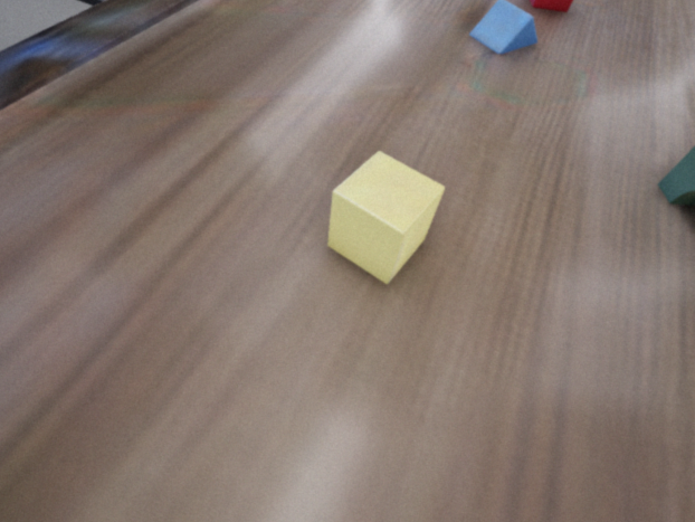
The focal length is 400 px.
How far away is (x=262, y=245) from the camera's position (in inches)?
6.23

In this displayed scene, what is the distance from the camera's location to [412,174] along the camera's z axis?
0.144 m

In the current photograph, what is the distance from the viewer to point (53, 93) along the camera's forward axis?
200 mm

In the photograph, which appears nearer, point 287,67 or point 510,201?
point 510,201

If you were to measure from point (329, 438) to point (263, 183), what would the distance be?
10.9 centimetres

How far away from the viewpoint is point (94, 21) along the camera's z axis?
23.5cm

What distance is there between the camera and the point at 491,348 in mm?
142

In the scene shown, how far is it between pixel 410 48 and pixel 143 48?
161mm

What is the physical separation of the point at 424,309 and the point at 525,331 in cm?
3.8

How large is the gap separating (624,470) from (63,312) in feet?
0.605

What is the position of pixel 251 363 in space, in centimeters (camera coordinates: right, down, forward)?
(-3.1, 3.3, 13.0)

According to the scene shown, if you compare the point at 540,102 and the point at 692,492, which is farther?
the point at 540,102

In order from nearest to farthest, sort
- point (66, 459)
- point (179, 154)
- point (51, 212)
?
point (66, 459)
point (51, 212)
point (179, 154)

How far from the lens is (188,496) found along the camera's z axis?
0.353 feet

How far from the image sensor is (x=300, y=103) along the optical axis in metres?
0.215

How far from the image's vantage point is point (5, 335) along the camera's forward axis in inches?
5.03

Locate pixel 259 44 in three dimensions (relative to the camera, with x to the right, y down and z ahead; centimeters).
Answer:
(-5.3, -13.2, 24.6)

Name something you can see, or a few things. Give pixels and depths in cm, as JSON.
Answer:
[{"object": "blue triangular block", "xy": [504, 38], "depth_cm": 26.7}, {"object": "yellow block", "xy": [371, 200], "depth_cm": 13.5}]
